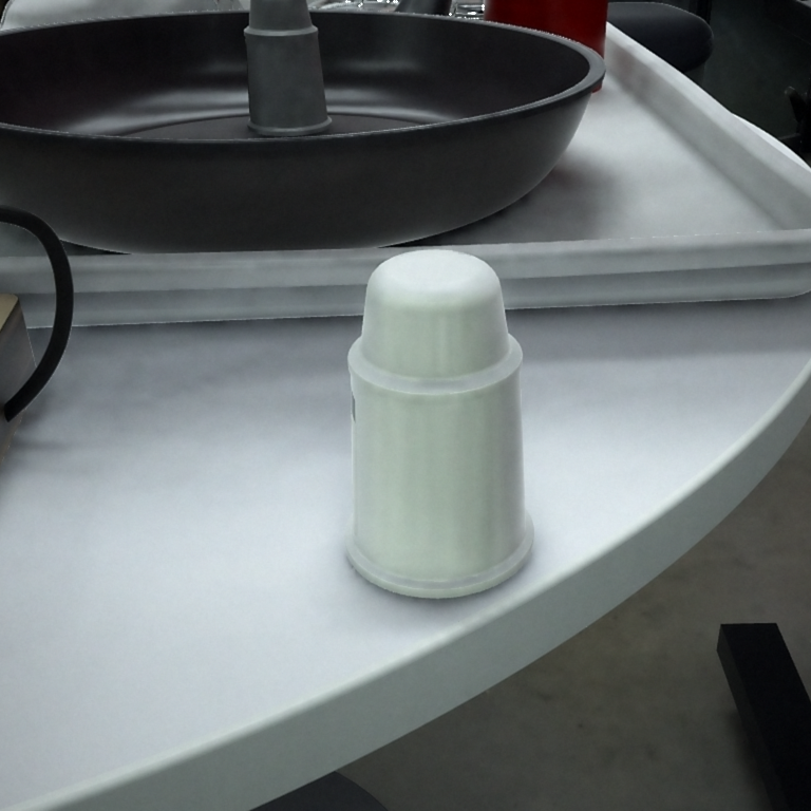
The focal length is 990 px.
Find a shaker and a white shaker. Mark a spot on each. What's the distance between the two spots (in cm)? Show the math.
Shaker: at (274, 100), depth ≈ 52.8 cm
White shaker: at (430, 346), depth ≈ 20.2 cm
Difference across the image ≈ 18.6 cm
Depth difference = 52.8 - 20.2 = 32.6 cm
Straight-line distance = sqrt(difference across the image^2 + depth difference^2) = sqrt(18.6^2 + 32.6^2) = 37.5 cm
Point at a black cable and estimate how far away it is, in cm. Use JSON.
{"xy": [50, 368], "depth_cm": 27.2}
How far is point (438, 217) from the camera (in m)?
0.388
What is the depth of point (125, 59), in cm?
55.8
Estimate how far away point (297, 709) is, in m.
0.198
